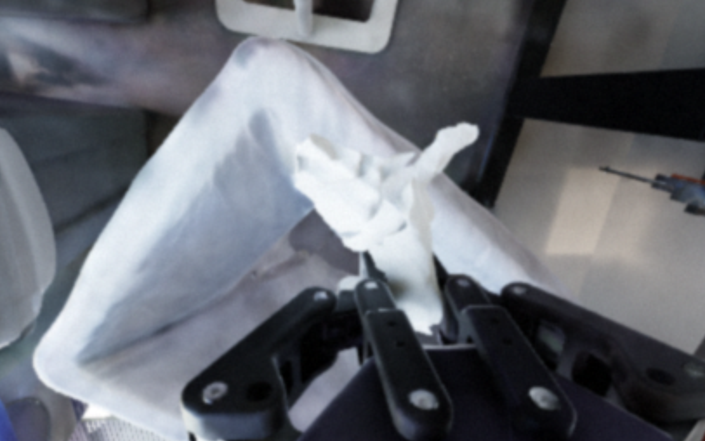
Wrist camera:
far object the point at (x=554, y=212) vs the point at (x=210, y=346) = The point at (x=554, y=212).
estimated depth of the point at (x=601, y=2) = 36 in.
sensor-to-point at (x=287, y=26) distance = 34 in.
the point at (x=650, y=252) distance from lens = 46 in.
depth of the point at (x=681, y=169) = 42 in.
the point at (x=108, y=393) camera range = 10 in.
